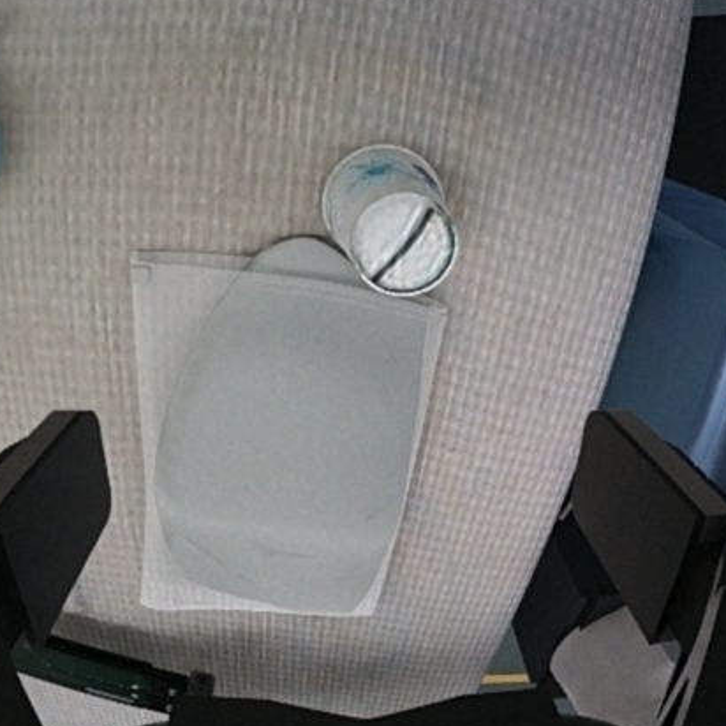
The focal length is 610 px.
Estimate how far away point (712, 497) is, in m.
0.068
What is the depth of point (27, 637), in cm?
7.1
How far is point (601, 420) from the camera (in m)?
0.094
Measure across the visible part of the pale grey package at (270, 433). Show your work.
True size: about 17.4 cm
Edge pixels: (141, 428), (419, 440)
Size in the image = sqrt((419 - 141)^2 + (440 - 428)^2) = 278 px
